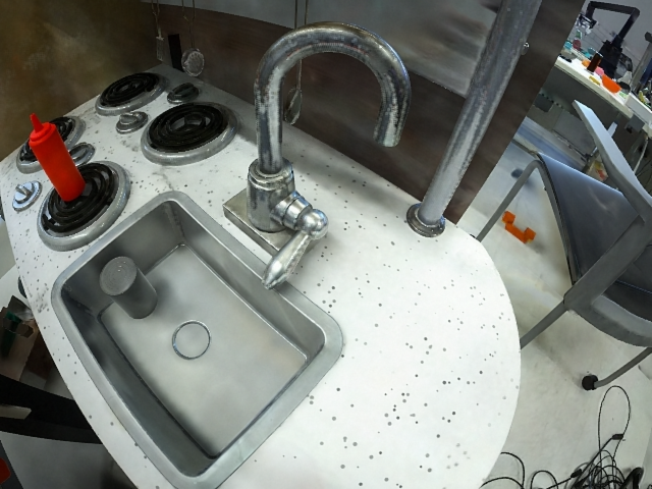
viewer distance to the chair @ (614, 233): 57.2 centimeters
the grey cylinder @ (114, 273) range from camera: 26.2 centimeters
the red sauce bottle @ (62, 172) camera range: 24.6 centimeters
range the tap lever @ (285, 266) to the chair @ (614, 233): 83.6 centimeters
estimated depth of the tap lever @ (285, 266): 24.0 centimeters
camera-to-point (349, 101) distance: 31.7 centimeters
